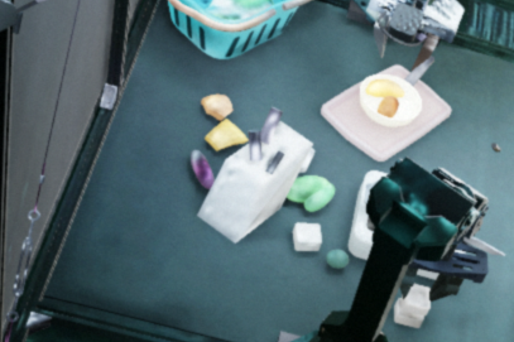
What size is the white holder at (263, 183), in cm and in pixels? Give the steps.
Actual span: about 19.3 cm
Edge pixels: (218, 232), (291, 128)
Apparent span = sqrt((291 - 218)^2 + (232 - 128)^2) = 127 px
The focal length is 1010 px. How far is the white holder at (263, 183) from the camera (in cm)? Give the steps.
Distance from the camera = focal length * actual span / apparent span = 1010 * 19.3 / 127 = 153.5 cm
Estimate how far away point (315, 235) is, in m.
1.570
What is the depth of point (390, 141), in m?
1.757
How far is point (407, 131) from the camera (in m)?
1.784
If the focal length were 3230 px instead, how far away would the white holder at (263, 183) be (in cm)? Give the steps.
Distance from the camera = focal length * actual span / apparent span = 3230 * 19.3 / 127 = 490.9 cm
